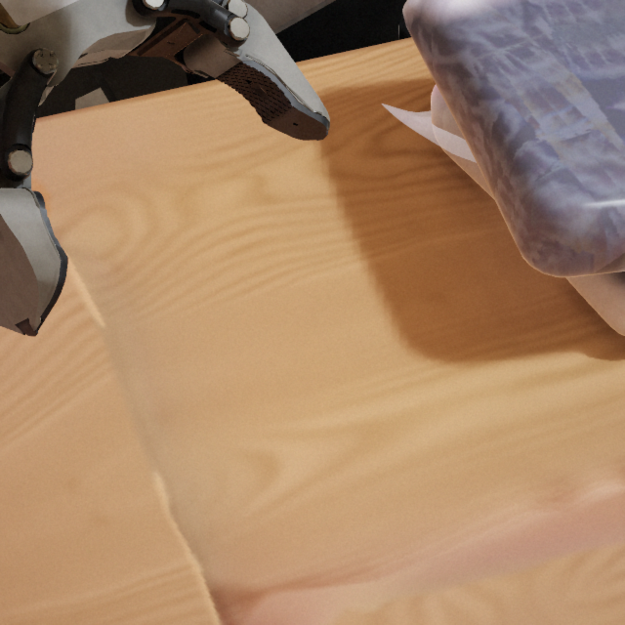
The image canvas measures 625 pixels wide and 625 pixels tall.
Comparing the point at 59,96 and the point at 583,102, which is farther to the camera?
the point at 59,96

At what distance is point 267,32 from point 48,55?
0.287 feet

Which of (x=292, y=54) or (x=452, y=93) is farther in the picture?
(x=292, y=54)

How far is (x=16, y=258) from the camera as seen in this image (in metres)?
0.530

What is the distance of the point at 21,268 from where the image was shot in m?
0.530

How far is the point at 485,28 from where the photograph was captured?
3.259 feet

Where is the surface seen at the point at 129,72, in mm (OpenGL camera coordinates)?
(-187, 244, -1847)

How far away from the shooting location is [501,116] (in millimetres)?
951

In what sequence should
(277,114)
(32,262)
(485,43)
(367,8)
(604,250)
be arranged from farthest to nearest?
(367,8) → (485,43) → (604,250) → (277,114) → (32,262)

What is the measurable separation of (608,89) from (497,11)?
0.083 m

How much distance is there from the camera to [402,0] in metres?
1.581

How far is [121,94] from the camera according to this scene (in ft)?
5.990

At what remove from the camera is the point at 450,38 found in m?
0.996

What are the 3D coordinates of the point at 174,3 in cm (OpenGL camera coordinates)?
(-4.3, 9.7, -56.7)

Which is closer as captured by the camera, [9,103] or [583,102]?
[9,103]

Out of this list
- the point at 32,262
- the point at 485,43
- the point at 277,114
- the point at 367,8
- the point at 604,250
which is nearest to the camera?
the point at 32,262

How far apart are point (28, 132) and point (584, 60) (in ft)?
1.666

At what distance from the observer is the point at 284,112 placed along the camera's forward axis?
1.984 ft

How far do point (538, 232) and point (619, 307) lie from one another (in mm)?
79

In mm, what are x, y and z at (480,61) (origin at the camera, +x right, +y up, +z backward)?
(91, 135, -975)

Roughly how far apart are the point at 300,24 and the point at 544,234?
67.2 centimetres

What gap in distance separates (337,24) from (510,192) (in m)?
0.660

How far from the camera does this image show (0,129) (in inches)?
21.06
